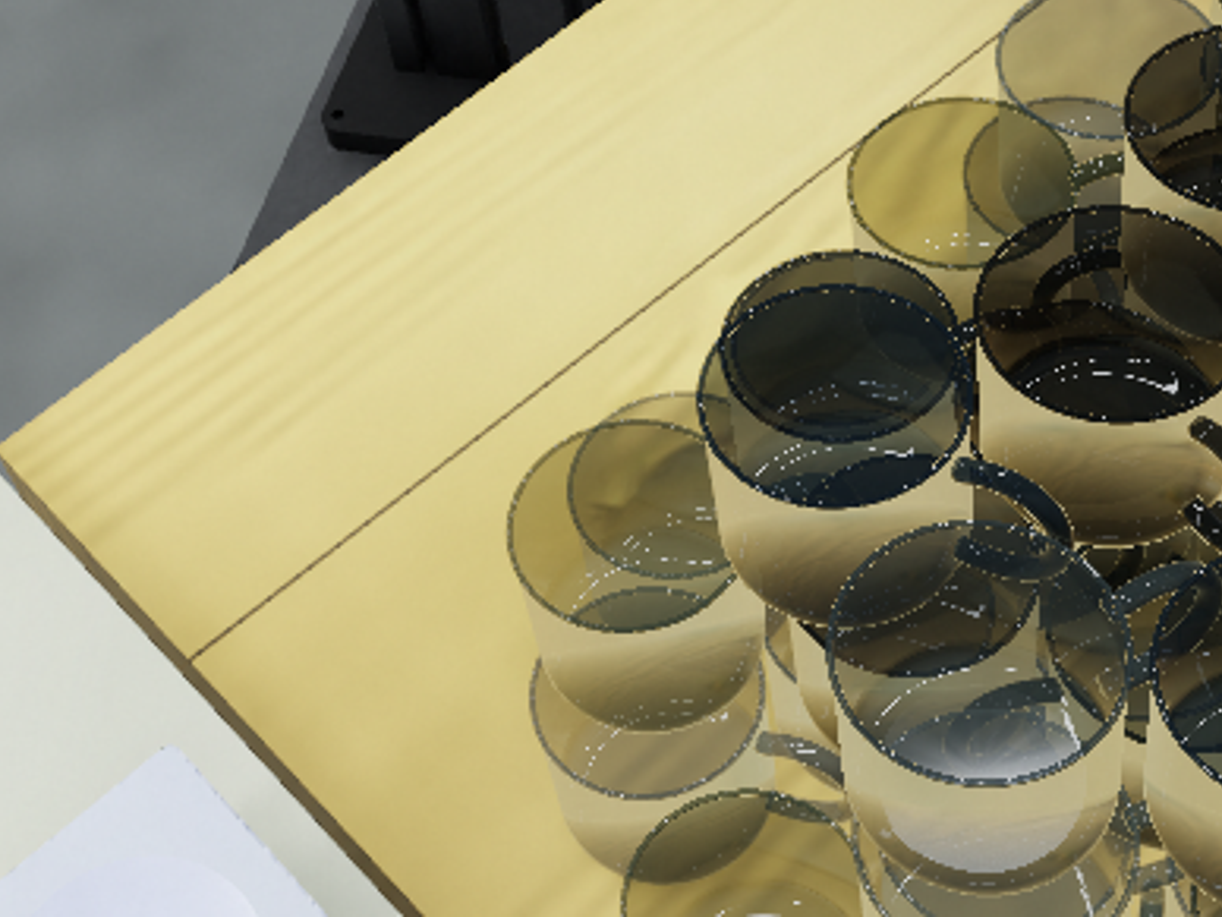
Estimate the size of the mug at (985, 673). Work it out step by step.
Actual span ≈ 6.8 cm
Edges: (914, 875), (1036, 532)
Span in pixels = √((1036 − 914)² + (875 − 532)²) = 364 px
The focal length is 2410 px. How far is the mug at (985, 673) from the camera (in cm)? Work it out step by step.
Distance = focal length × actual span ÷ span in pixels = 2410 × 6.8 ÷ 364 = 45.0 cm
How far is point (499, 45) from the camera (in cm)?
122.0
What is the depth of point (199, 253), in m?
1.73
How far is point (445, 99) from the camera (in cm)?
122.1
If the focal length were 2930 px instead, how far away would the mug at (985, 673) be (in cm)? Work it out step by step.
Distance = focal length × actual span ÷ span in pixels = 2930 × 6.8 ÷ 364 = 54.7 cm
